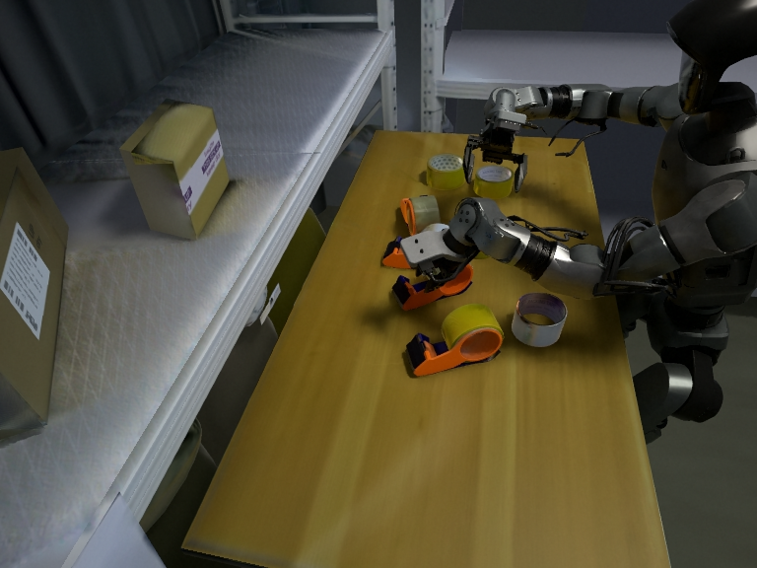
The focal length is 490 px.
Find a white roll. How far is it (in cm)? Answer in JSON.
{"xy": [541, 339], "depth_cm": 83.1}
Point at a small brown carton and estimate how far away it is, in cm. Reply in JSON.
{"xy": [180, 144], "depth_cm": 63.3}
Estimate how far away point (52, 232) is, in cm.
65.2
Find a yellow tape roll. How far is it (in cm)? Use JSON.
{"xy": [492, 183], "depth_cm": 115.7}
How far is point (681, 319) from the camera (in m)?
0.89
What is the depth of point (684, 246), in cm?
62.7
